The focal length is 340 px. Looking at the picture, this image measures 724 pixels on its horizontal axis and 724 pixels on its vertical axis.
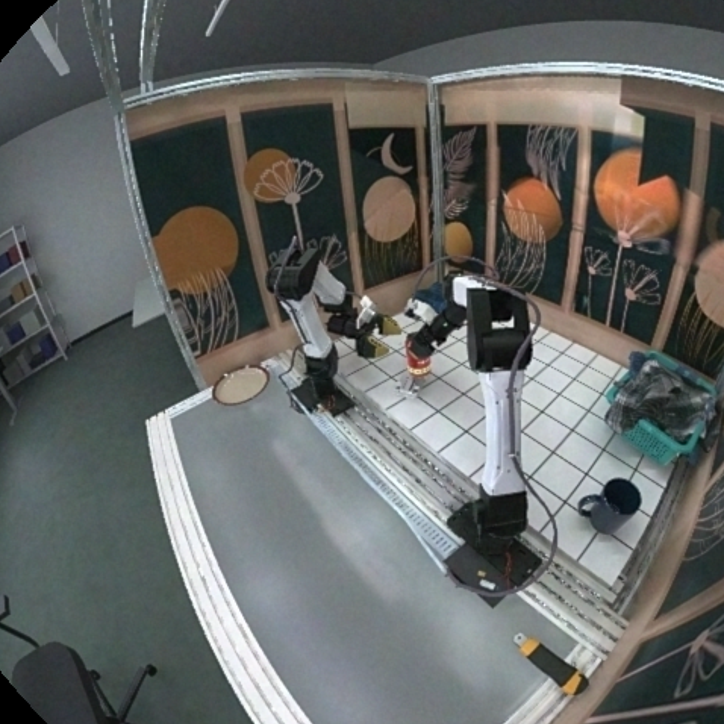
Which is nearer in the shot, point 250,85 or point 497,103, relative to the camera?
point 250,85

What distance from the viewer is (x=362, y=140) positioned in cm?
100.5

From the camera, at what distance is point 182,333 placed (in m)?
0.964

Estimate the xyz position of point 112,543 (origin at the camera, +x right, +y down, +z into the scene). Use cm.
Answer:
(-141.4, 98.5, 136.3)

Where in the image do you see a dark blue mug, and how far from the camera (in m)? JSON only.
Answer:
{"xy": [609, 520], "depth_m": 0.466}

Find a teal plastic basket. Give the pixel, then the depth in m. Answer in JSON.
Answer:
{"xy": [662, 461], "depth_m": 0.563}

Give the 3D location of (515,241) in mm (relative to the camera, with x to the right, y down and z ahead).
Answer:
(546, -438, 1088)

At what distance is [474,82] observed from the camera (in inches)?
34.44

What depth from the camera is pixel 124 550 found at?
4.368 feet

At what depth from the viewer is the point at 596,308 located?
3.024 feet

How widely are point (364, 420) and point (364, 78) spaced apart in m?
1.089

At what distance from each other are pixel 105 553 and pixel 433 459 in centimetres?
187.8

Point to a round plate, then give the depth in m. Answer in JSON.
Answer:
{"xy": [258, 379], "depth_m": 1.076}

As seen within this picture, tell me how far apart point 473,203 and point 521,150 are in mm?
307

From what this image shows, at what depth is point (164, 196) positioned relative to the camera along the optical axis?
0.757m

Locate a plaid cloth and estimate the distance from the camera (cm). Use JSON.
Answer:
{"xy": [658, 383], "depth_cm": 60.4}

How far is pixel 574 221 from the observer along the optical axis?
0.860 meters

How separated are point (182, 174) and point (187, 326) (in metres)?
0.452

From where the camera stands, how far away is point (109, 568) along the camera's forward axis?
1231mm

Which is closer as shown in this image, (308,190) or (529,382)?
(529,382)
